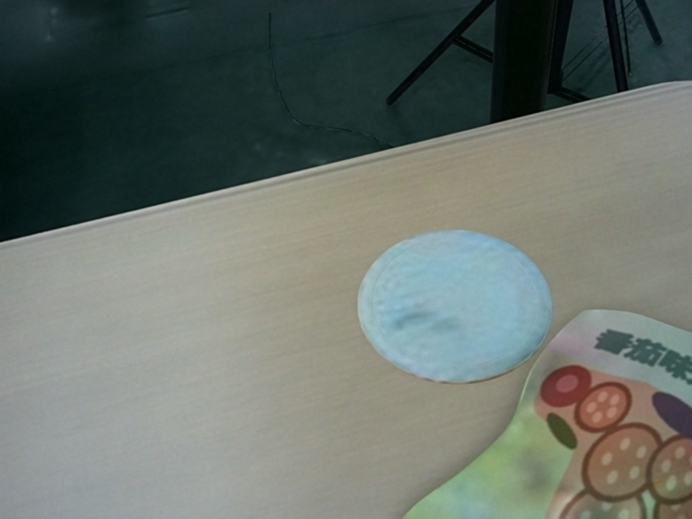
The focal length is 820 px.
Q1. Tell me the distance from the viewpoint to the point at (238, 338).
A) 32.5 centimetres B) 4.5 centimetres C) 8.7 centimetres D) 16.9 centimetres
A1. A

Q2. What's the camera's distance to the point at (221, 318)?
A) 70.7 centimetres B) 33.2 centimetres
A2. B

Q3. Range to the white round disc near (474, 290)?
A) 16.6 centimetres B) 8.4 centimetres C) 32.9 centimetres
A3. C

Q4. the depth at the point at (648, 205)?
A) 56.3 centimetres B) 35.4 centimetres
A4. B

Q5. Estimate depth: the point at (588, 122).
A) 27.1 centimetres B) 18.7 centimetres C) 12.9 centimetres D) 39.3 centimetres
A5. D

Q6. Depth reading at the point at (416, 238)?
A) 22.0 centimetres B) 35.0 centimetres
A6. B

